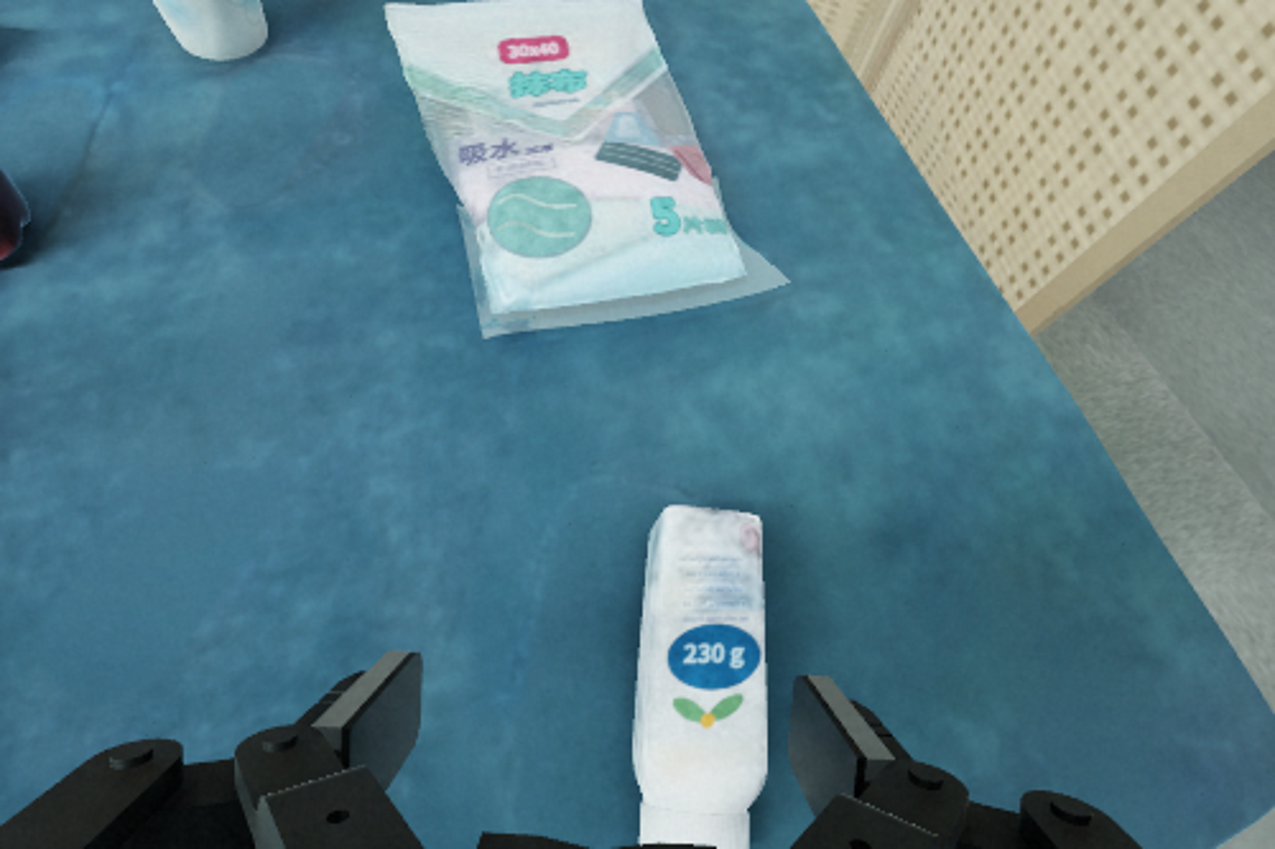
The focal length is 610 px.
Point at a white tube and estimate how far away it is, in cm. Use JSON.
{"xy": [697, 761], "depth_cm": 22.1}
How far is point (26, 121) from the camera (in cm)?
34.5
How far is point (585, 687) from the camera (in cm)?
26.9
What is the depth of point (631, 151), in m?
0.37
